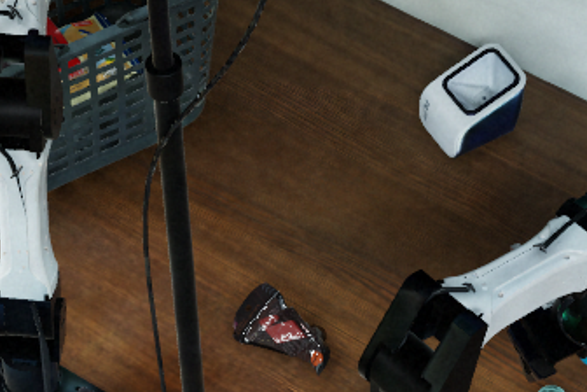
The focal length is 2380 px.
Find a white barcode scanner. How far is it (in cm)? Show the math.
Position in the image: (486, 74)
Edges: (431, 134), (522, 70)
Apparent span = sqrt((522 - 431)^2 + (134 - 70)^2) = 111 px
Real span ≈ 13.9 cm
Distance = focal length * real span / apparent span = 2380 * 13.9 / 111 = 298.0 cm
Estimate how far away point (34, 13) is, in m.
2.456
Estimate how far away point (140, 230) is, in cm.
291.5
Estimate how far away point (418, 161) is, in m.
2.970
